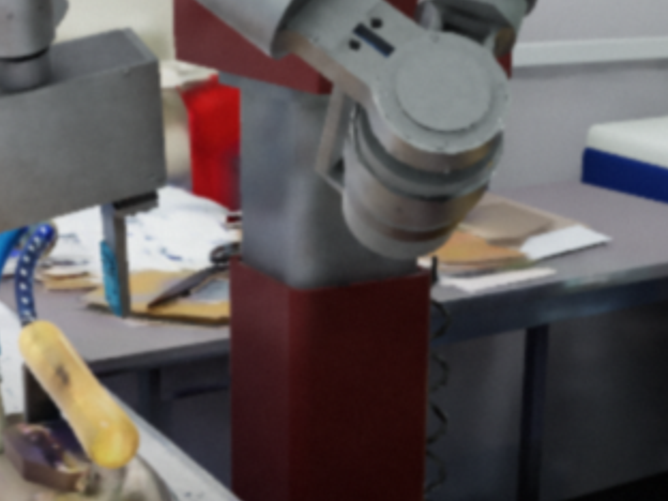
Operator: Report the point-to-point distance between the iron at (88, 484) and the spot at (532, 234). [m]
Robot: 1.34 meters
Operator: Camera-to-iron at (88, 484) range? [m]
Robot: 0.83 meters
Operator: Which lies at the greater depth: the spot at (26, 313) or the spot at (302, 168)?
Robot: the spot at (302, 168)
